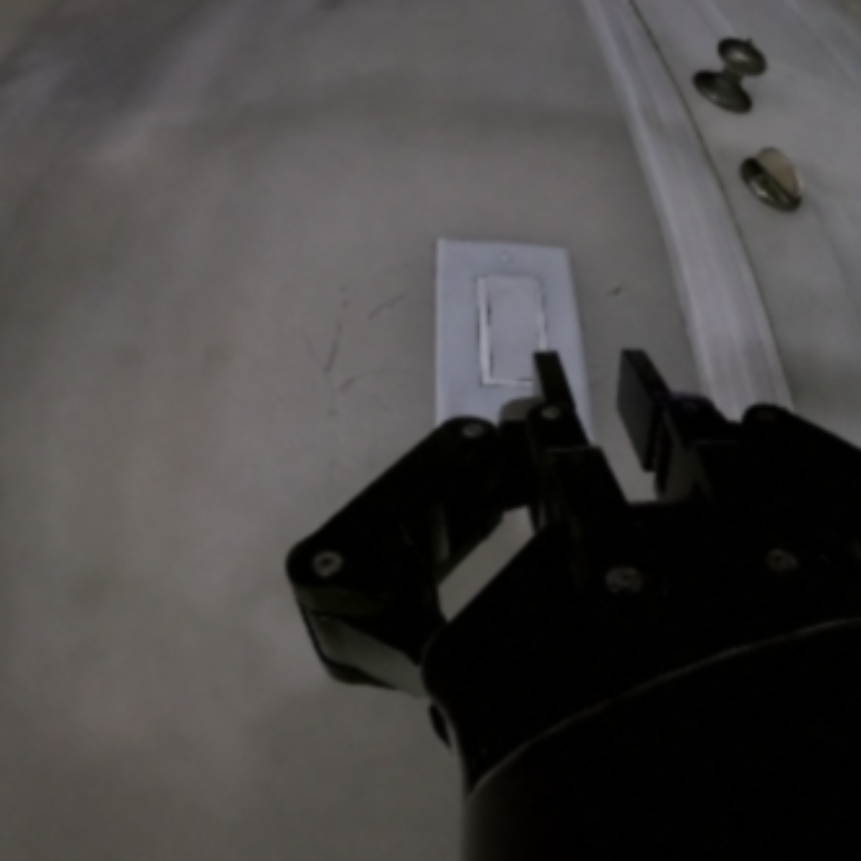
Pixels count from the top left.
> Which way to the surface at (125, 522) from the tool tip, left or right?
Left.
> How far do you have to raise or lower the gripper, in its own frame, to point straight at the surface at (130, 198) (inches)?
Up 2.4 in.
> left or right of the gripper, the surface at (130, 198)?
Left.
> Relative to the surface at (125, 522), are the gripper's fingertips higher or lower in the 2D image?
Higher.
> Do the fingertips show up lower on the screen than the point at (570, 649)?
No.
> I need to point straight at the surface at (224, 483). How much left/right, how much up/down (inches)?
Left 6.1 in, then down 2.6 in.
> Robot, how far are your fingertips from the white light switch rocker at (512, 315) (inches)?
4.7 in.
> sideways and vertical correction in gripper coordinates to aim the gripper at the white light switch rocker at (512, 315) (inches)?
Left 0.6 in, then down 0.6 in.
